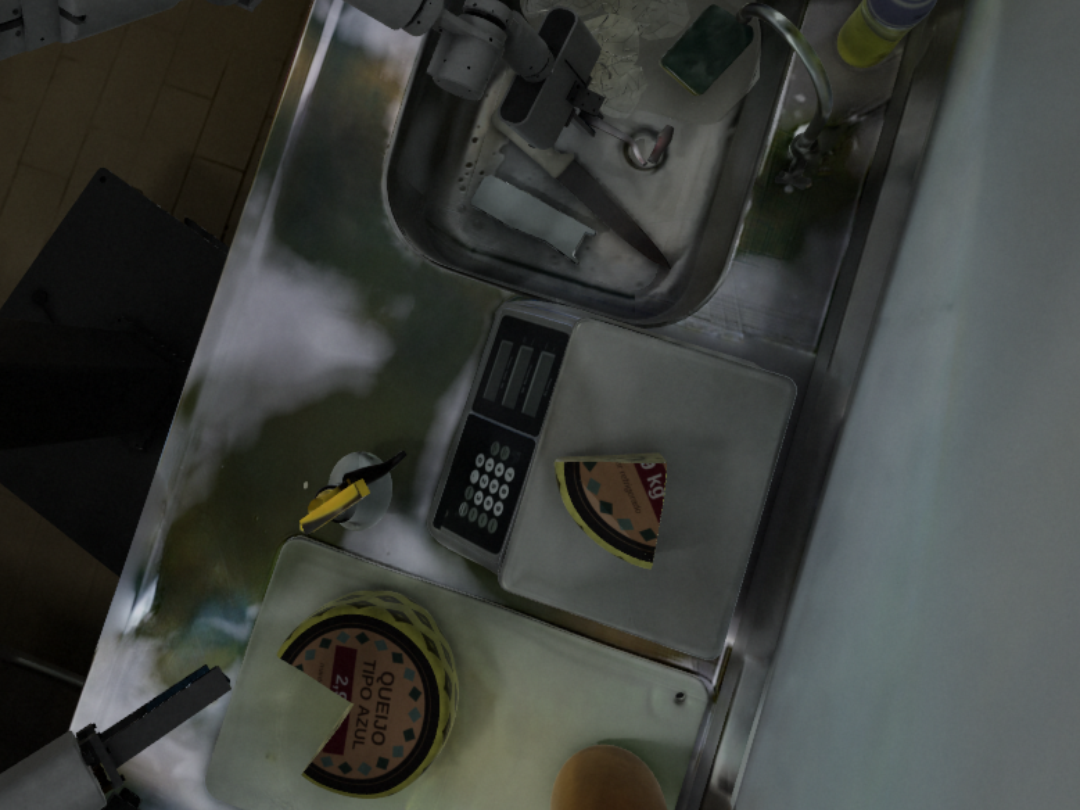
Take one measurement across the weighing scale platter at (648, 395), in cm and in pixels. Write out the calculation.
Physical size ≈ 28.7 cm
Opposite edges: (605, 625), (690, 346)
Apparent size = √((690 - 605)² + (625 - 346)²) = 292 px
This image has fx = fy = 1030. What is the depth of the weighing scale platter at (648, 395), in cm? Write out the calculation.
Distance = focal length · physical size / apparent size = 1030 · 28.7 / 292 = 101.2 cm
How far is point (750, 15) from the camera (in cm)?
107.6
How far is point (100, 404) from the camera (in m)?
1.59
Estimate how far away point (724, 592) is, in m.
1.01
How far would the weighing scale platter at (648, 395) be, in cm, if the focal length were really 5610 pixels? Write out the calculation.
Distance = focal length · physical size / apparent size = 5610 · 28.7 / 292 = 551.4 cm
